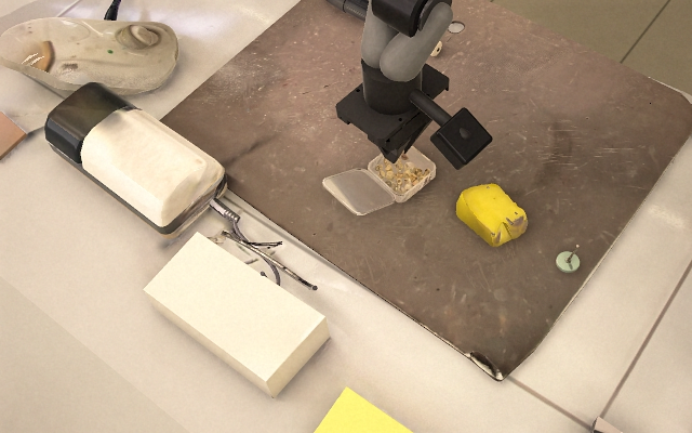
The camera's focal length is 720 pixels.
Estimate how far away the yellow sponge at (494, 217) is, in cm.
74.1
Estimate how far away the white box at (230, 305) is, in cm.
72.0
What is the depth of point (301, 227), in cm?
78.1
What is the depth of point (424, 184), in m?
0.80
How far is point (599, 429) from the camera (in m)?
0.62
